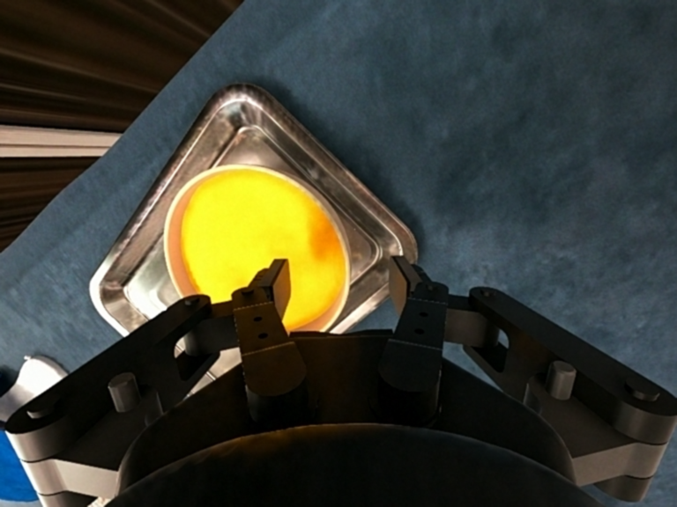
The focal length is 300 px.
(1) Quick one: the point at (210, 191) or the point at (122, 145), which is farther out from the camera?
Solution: point at (122, 145)
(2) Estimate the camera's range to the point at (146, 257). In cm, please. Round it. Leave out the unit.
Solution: 26
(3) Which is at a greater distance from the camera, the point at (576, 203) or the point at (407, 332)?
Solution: point at (576, 203)
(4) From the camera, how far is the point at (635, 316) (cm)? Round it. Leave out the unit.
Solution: 19
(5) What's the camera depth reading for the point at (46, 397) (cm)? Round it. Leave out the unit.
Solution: 6
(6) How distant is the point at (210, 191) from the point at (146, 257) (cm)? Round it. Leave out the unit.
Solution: 13
